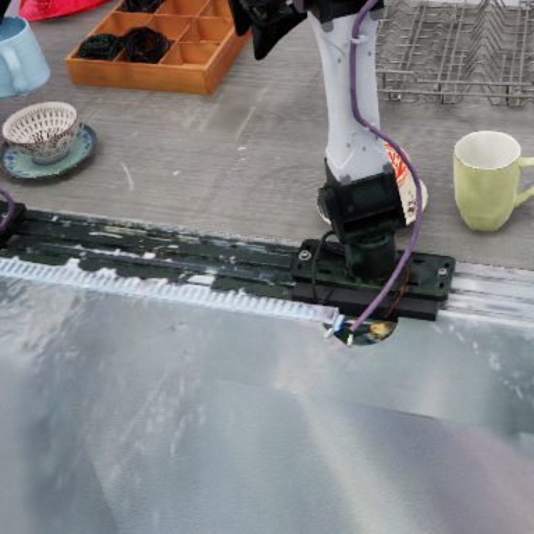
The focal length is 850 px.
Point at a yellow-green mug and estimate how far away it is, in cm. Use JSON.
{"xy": [488, 159], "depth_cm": 112.7}
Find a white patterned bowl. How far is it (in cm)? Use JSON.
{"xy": [45, 120], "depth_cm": 134.1}
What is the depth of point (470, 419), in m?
0.910
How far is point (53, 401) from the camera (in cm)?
97.1
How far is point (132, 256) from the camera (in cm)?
114.4
